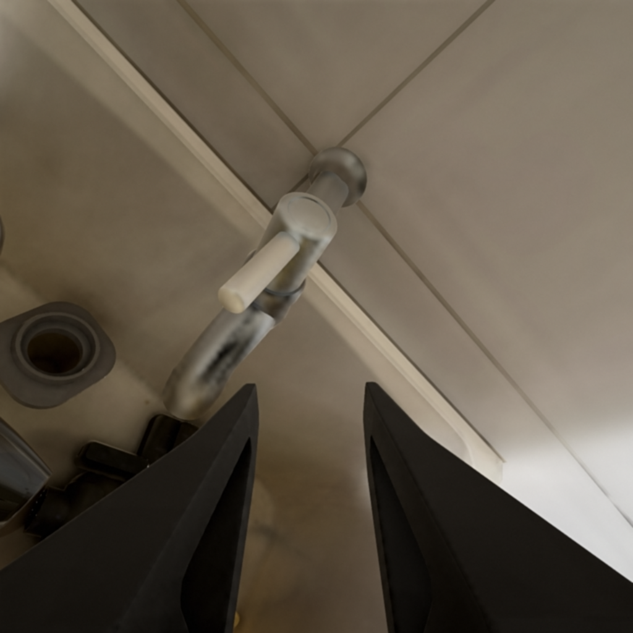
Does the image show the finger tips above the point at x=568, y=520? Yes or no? yes
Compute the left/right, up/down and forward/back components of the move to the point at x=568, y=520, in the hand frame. 243 millimetres to the right, 287 millimetres down and 146 millimetres forward
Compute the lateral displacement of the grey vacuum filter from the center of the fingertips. 237 millimetres to the left
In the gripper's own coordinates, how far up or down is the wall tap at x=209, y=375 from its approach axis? 22 millimetres down
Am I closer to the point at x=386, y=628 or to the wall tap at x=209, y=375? the wall tap at x=209, y=375
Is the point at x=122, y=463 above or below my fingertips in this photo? below
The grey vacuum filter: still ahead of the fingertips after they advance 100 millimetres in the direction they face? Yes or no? yes
